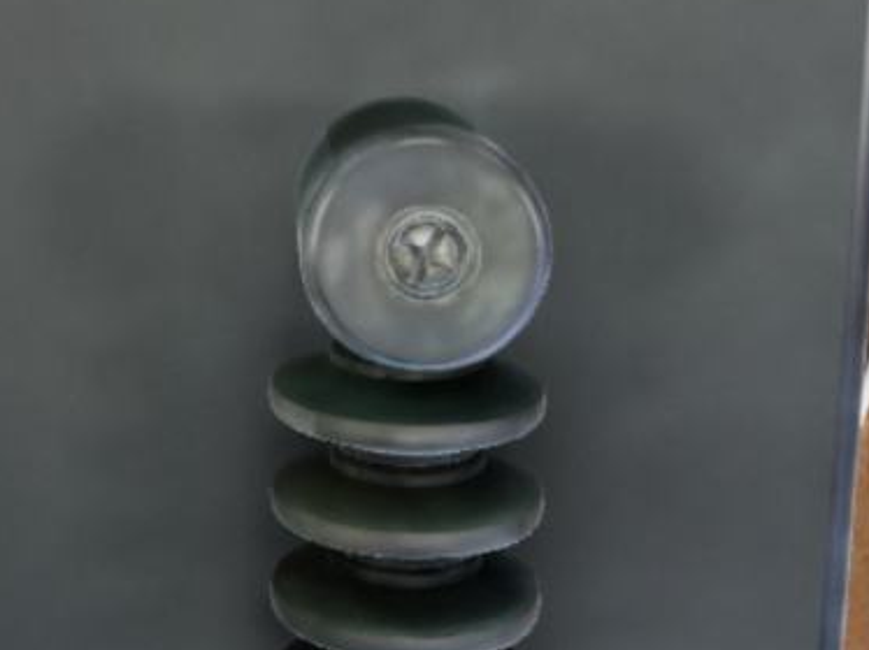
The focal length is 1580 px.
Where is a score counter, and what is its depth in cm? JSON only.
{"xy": [454, 242], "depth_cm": 16.5}
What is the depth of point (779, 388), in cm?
20.1
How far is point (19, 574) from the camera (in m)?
0.21
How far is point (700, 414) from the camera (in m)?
0.20
